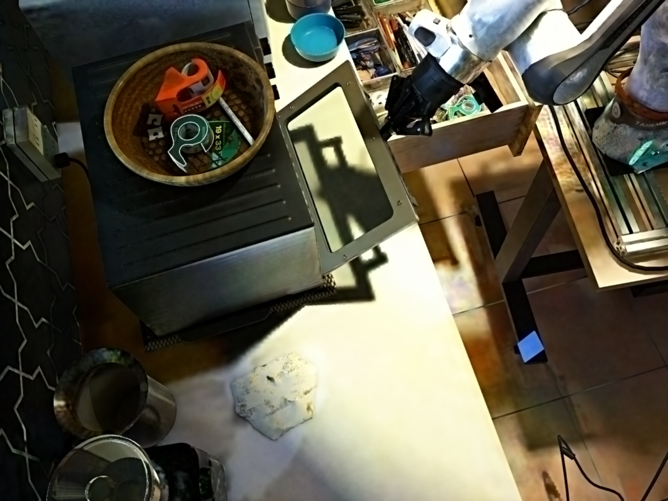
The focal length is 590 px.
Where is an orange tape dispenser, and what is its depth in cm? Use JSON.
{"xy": [206, 94], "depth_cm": 86.7}
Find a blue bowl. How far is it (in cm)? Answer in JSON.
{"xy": [315, 43], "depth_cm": 129.5}
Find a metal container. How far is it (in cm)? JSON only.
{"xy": [83, 401], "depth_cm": 86.9}
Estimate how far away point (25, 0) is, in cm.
97.1
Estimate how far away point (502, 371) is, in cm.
191.5
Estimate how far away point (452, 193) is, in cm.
219.8
